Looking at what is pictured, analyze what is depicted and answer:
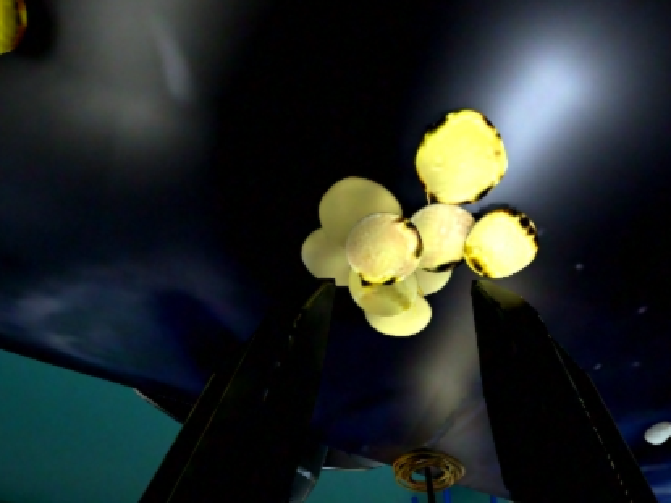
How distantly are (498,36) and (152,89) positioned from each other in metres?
0.122

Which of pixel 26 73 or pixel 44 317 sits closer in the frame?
pixel 26 73

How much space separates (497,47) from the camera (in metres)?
0.101

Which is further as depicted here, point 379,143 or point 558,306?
point 558,306

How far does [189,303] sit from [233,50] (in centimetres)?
12.4

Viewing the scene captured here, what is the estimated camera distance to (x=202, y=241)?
0.554 ft

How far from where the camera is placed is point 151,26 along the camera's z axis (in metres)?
0.125

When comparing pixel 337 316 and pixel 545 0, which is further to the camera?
pixel 337 316

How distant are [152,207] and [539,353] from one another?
16.1 cm

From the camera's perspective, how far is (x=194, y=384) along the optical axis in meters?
0.231

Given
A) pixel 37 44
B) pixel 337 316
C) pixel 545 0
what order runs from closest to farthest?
pixel 545 0
pixel 37 44
pixel 337 316

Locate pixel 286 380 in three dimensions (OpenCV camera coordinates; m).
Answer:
(-0.008, 0.025, 0.067)

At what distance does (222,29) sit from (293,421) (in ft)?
0.397

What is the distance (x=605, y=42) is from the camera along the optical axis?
0.092 m

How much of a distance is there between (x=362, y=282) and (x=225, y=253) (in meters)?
0.066

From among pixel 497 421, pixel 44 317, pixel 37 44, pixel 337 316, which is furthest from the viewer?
pixel 44 317

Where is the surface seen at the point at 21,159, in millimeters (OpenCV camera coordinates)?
(-120, -37, 164)

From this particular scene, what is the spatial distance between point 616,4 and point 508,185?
6.4 centimetres

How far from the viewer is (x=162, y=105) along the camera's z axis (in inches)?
5.45

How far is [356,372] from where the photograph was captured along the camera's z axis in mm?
200

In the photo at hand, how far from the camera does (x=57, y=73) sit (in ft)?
0.463

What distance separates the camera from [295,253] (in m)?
0.162

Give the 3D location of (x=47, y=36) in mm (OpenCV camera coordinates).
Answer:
(-92, -72, 135)
